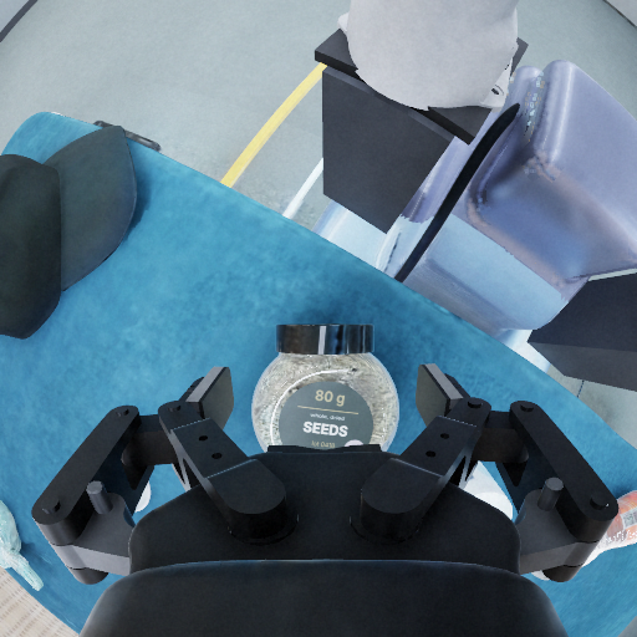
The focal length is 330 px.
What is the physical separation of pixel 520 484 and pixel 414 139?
304mm

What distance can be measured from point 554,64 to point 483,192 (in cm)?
20.1

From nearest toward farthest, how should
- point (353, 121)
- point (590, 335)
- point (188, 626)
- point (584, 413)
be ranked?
point (188, 626) → point (584, 413) → point (353, 121) → point (590, 335)

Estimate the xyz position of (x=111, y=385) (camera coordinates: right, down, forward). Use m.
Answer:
(-0.185, 0.060, 0.249)

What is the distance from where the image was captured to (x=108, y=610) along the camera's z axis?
20 millimetres

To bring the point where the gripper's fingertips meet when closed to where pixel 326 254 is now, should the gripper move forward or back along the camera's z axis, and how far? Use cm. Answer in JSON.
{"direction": "forward", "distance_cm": 9.6}

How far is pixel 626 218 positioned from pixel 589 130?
0.10 meters

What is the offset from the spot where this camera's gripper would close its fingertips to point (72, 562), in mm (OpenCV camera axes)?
(-61, 29, -105)

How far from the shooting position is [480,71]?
18.9cm

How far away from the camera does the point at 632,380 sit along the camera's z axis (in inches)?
13.47

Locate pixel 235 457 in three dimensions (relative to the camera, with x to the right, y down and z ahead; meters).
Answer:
(-0.019, 0.032, 0.070)

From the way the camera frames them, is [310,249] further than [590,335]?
No

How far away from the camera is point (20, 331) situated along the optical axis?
0.754ft

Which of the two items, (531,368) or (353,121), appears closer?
(531,368)

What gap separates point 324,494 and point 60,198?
0.31 metres

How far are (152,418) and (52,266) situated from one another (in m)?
0.23

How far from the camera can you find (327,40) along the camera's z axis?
0.777ft

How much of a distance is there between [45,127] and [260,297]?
14.45 inches

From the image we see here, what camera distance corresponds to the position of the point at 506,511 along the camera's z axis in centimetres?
16.6

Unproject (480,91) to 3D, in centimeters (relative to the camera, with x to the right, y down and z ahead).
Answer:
(14.2, -19.8, 21.4)

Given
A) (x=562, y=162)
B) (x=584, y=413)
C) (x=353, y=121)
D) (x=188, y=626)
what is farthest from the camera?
(x=353, y=121)

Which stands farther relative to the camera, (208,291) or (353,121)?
(353,121)

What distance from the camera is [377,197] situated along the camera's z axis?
45.7 centimetres

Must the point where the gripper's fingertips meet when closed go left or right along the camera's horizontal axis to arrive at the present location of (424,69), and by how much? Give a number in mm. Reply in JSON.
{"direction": "right", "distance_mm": 81}

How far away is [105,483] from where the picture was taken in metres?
0.07

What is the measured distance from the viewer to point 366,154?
1.189 ft

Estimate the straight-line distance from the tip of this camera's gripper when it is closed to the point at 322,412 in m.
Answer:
0.04
